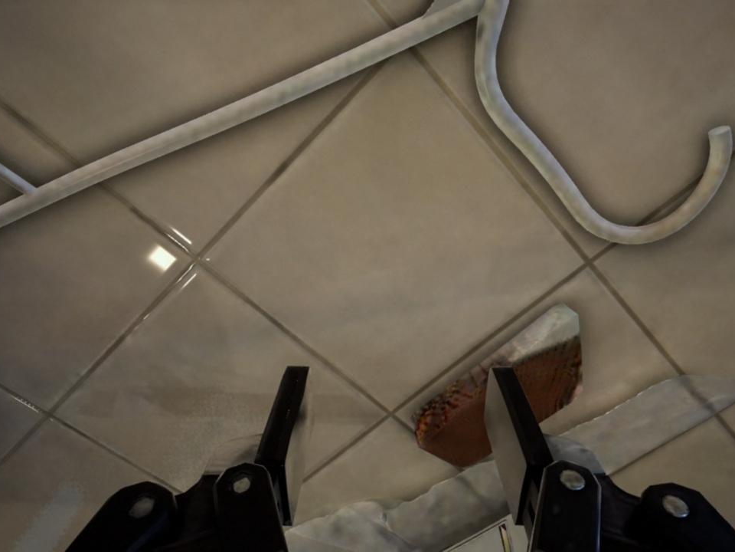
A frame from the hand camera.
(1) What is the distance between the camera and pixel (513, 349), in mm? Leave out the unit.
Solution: 195
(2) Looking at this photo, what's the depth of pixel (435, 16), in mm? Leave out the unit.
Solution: 145
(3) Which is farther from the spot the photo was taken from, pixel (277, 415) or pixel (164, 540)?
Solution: pixel (277, 415)
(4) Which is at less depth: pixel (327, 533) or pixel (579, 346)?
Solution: pixel (579, 346)
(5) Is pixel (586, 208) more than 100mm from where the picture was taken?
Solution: yes
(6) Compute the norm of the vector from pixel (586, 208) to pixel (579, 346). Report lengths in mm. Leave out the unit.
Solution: 54
